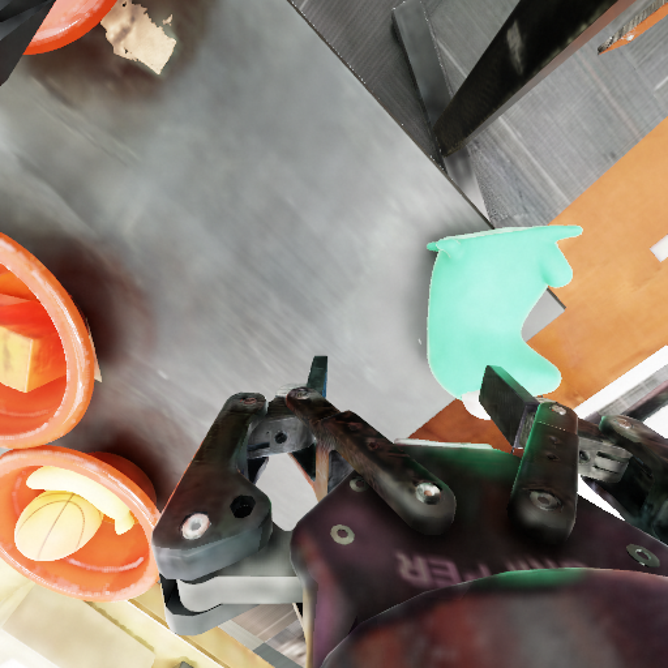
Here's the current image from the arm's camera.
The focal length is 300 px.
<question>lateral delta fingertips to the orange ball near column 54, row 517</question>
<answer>left 11.1 inches</answer>
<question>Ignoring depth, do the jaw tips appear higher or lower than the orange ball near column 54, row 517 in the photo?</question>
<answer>higher</answer>
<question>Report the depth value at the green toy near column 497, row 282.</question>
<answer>approximately 6.8 inches</answer>
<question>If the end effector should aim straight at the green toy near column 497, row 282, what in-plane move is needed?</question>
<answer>right 2.2 inches, up 1.7 inches</answer>
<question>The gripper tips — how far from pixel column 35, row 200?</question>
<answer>approximately 11.6 inches</answer>
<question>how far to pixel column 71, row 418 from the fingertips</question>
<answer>approximately 9.6 inches</answer>
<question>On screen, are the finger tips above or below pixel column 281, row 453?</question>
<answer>above</answer>
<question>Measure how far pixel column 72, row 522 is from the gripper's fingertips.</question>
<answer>approximately 12.7 inches</answer>
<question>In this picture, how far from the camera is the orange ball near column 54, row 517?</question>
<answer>approximately 10.4 inches</answer>
